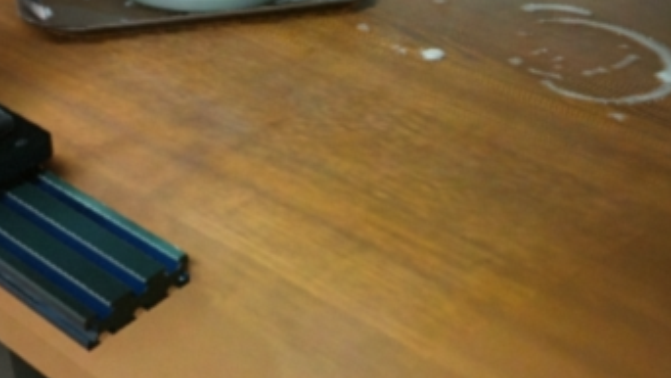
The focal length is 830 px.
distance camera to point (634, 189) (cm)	50.2
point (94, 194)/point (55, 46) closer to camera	point (94, 194)
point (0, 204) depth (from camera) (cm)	43.2
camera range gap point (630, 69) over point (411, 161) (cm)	12.4
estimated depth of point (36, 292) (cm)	38.6
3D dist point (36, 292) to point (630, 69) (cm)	46.9
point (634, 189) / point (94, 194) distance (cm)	31.9
